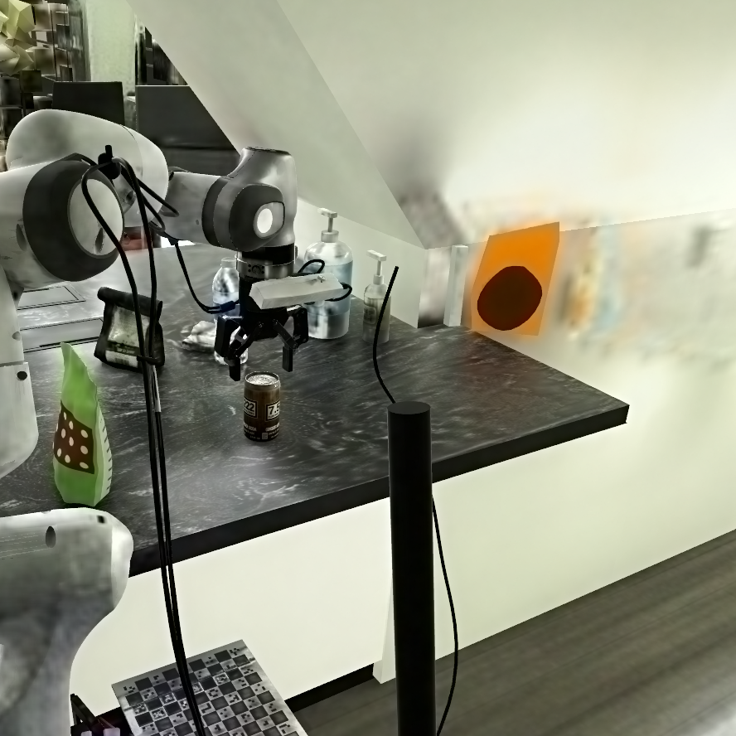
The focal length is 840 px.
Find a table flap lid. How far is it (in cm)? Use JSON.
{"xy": [80, 332], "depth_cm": 175.2}
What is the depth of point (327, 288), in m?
1.204
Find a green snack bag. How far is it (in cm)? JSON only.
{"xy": [75, 471], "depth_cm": 115.2}
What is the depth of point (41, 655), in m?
0.742
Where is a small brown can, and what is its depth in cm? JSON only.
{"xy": [254, 418], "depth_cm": 133.2}
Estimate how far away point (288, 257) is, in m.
1.218
